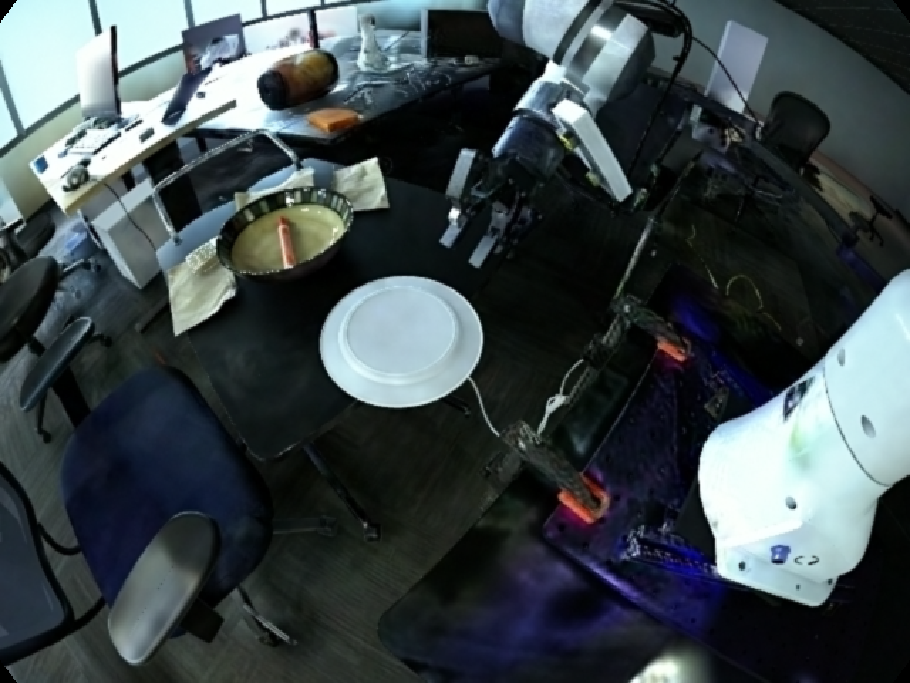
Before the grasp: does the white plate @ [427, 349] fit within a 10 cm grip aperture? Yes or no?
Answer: No.
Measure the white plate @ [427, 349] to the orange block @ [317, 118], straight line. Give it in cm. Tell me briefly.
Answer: Just about 116.6 cm.
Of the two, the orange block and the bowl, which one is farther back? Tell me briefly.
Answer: Looks like the orange block.
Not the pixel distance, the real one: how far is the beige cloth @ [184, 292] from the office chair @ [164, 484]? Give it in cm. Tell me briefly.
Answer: Around 35.8 cm.
